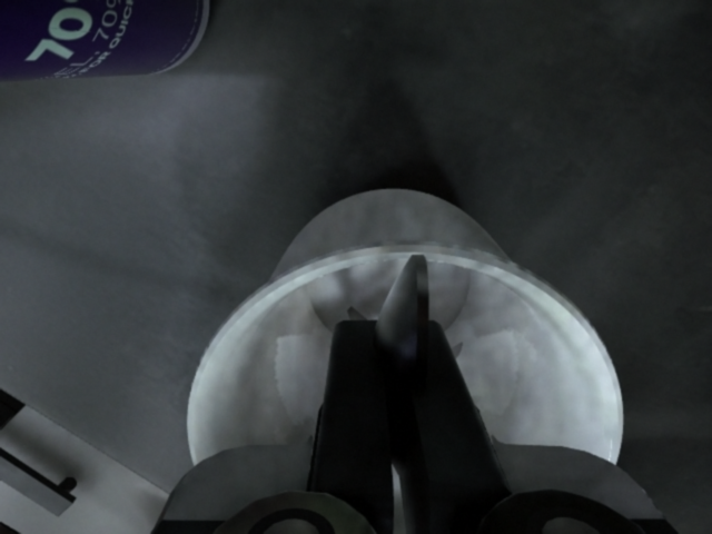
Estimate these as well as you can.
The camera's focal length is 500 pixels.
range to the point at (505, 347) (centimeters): 15.5
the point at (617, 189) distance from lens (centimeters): 18.2
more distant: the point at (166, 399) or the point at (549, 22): point at (166, 399)
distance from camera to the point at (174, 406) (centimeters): 22.3
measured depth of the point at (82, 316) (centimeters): 20.6
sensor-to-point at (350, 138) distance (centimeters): 17.7
